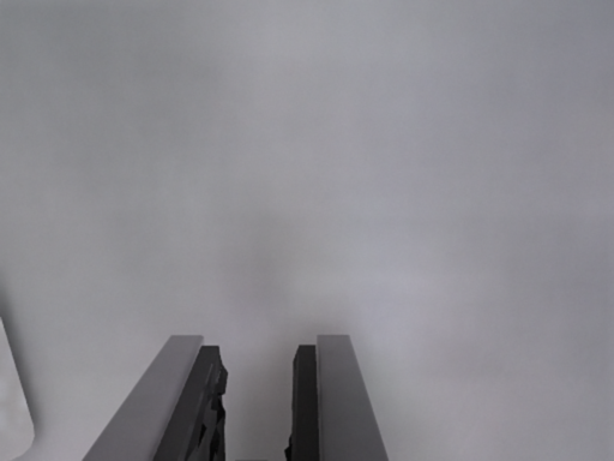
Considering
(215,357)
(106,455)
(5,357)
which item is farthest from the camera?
(5,357)

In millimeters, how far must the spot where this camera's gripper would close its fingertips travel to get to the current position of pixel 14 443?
65

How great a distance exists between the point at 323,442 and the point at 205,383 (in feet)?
0.055

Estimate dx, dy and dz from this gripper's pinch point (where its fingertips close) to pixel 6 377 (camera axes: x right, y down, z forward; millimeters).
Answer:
(-47, 2, 34)

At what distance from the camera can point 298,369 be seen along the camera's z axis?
0.065 metres

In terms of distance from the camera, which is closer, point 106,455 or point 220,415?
point 106,455

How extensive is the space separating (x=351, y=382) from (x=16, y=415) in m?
0.080

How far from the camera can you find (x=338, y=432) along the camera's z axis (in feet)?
0.168

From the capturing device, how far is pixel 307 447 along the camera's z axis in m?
0.050

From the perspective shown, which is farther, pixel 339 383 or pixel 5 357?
pixel 5 357

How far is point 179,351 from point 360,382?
2.1 centimetres

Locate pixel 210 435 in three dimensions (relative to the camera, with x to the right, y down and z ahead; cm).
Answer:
(-1.0, 2.2, 6.5)

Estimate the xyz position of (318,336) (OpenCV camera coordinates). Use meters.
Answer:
(0.001, 0.012, 0.072)

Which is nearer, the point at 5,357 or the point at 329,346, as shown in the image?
the point at 329,346

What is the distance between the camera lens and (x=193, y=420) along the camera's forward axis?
0.056 m

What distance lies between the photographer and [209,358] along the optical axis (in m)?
0.068

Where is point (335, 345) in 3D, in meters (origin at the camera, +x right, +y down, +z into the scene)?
(0.003, 0.013, 0.069)

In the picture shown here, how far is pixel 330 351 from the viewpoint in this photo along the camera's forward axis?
6.8 cm

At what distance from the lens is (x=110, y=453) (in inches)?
1.90

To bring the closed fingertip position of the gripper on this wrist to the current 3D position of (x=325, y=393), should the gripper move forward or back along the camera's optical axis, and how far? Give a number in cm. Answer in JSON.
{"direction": "back", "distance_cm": 1.6}

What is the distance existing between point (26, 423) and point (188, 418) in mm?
75

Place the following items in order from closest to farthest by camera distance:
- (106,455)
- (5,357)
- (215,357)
(106,455), (215,357), (5,357)

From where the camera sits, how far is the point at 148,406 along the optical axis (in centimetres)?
5.6

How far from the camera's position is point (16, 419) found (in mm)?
113

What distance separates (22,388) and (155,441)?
2.90 inches
